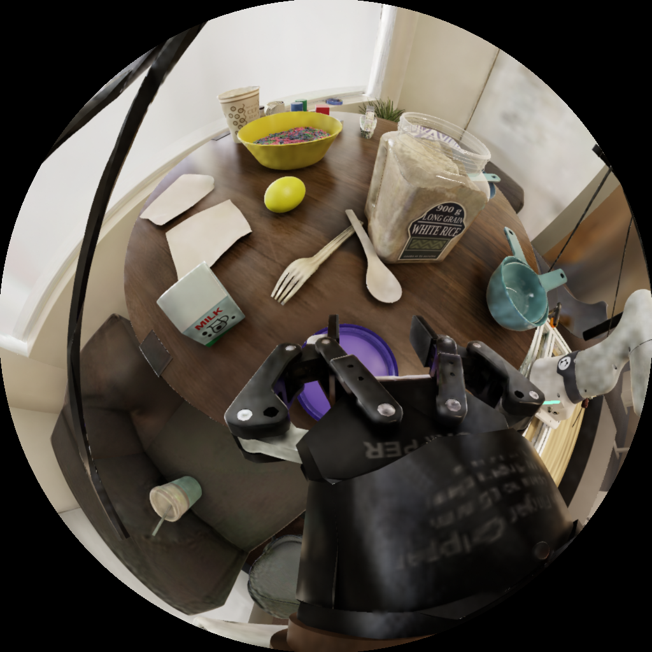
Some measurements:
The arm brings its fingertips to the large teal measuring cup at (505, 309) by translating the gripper 16.0 cm right, 0.5 cm up and 3.8 cm forward.
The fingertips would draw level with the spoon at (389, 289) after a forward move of 8.0 cm.
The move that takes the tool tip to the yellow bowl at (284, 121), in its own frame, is 12.7 cm left, 29.7 cm up and 29.1 cm forward.
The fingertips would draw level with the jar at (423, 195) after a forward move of 3.2 cm.
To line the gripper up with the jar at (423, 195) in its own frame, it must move 10.2 cm up.
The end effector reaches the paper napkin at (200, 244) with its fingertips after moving 20.0 cm left, 6.1 cm up and 10.7 cm forward.
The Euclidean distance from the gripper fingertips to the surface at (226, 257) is 19.4 cm.
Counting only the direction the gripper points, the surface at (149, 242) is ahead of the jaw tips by 12.5 cm.
